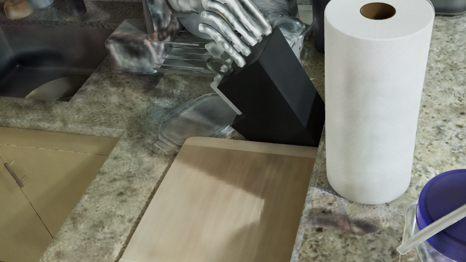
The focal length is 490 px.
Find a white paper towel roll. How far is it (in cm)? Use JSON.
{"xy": [371, 29], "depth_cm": 56.3}
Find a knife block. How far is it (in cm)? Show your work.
Pixel: (270, 69)
Opposite edges: (208, 0), (296, 145)
Size in the image = √((296 - 208)² + (145 - 0)²) = 170 px
True size ≈ 32.4 cm
Distance from the camera = focal length · true size / size in the image = 490 · 32.4 / 170 = 93.4 cm
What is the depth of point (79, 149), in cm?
124.4
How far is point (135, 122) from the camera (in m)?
1.121
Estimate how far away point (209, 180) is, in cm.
93.8
